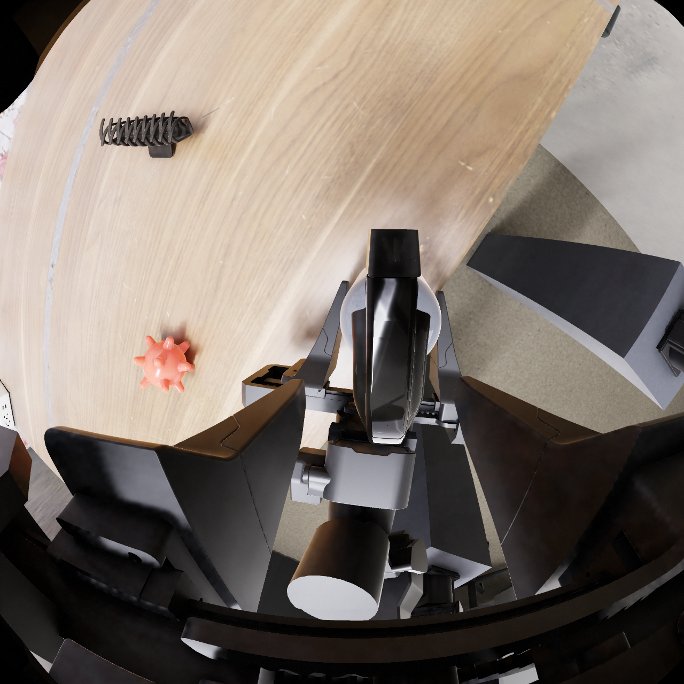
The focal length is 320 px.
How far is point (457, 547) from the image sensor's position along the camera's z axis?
0.410 meters

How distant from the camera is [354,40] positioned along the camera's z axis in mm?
199

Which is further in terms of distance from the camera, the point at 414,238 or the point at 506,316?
the point at 506,316

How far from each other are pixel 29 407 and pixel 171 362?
0.577 meters

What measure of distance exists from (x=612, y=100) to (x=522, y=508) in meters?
0.925

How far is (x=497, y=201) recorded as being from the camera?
0.771 ft

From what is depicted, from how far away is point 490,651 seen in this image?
20 millimetres

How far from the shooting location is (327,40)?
20.2cm

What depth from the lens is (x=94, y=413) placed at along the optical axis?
410 millimetres

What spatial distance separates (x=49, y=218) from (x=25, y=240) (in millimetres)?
97

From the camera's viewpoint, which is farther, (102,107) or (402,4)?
(102,107)

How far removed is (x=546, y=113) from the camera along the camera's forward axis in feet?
0.641

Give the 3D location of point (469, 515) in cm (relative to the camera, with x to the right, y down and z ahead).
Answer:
(23.4, 31.8, 49.5)

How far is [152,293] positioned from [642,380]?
0.584m

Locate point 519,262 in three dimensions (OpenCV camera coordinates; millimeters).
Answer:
(415, -187, 656)

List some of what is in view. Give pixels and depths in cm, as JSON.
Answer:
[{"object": "red spiky ball", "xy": [161, 356], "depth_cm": 28.9}, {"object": "black hair clip", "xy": [166, 131], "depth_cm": 23.7}]

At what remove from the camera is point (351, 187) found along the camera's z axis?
251mm

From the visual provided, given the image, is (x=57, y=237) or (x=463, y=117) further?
(x=57, y=237)
